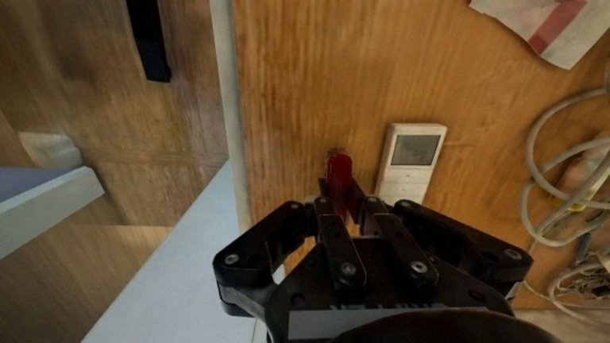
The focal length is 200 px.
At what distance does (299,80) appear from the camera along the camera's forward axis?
0.150 metres

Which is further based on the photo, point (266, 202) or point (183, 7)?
point (183, 7)

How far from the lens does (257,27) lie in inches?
5.28

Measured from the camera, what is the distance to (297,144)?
17.3 cm

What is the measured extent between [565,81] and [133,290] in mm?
419

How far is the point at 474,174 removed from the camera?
19.1 cm

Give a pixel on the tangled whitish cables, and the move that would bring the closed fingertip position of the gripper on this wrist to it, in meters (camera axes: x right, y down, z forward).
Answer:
(536,175), offset (0.154, -0.011, -0.017)

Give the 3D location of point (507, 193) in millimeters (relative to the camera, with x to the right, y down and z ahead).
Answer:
(208, 22, 202)

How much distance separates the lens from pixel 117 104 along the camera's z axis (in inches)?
33.15

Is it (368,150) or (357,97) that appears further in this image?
(368,150)

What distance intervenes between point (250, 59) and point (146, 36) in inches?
30.87

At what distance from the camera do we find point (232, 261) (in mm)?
78

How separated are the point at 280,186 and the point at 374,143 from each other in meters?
0.095

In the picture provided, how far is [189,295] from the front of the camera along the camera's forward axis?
0.630 ft

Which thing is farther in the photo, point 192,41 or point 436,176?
point 192,41

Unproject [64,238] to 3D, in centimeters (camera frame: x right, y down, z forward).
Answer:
(-142.3, 39.7, 117.1)

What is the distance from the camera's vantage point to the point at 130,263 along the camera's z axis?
1.280m

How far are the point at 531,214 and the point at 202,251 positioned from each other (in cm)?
37.5
